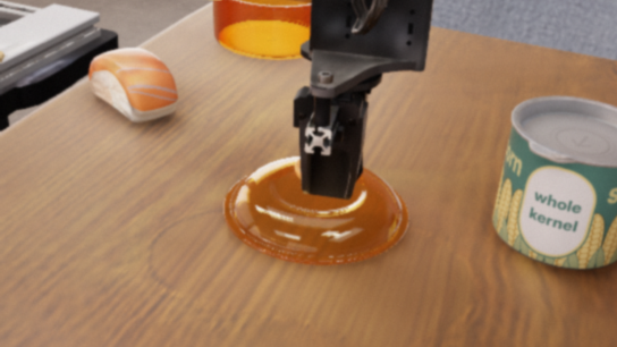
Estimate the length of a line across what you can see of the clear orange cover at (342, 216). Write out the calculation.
Real size ≈ 8.7 cm
Edge pixels: (224, 198), (407, 227)
Size in the image = √((407 - 224)² + (227 - 198)²) = 185 px
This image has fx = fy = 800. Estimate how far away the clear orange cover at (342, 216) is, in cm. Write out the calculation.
Distance from the camera = focal length · real size / size in the image = 800 · 8.7 / 185 = 37.6 cm
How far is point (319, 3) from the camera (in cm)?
31.4
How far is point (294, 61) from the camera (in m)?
0.544
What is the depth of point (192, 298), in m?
0.321
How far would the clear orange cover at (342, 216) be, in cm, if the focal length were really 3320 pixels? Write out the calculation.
Distance from the camera = focal length · real size / size in the image = 3320 · 8.7 / 185 = 156.1 cm
